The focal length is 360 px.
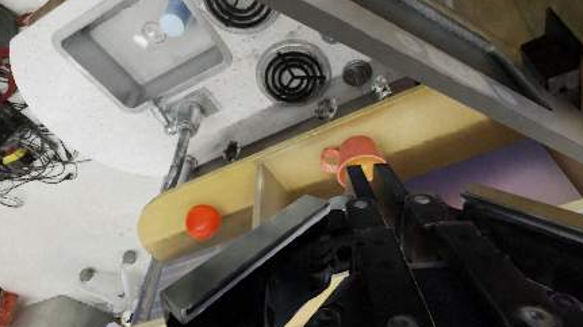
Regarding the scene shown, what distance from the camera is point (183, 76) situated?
25.82 inches

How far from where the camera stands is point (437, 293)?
83 millimetres

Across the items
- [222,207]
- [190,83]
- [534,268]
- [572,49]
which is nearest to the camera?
[534,268]

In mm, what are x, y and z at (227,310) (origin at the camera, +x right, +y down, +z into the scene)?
(-14, 33, 84)

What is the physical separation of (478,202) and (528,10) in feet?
0.937

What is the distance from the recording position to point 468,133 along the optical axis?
41.7 centimetres

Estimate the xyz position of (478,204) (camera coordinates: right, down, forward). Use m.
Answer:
(0.060, 0.013, 0.115)

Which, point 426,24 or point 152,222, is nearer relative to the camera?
point 426,24

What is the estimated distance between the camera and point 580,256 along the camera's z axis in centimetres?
9.3

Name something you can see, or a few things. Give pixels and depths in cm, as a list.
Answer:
- sink (152, 65): 69.1 cm
- faucet (184, 138): 60.6 cm
- grey rectangular panel (459, 66): 19.4 cm
- orange cup (351, 150): 39.6 cm

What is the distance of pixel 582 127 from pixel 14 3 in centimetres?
142.4

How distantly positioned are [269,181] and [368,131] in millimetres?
134

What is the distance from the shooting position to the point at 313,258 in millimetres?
117

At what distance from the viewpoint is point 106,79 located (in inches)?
25.78

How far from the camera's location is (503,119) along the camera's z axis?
19.2 cm

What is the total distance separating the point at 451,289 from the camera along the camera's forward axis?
0.084m

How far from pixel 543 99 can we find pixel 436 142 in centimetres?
17.9

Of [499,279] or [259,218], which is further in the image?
[259,218]
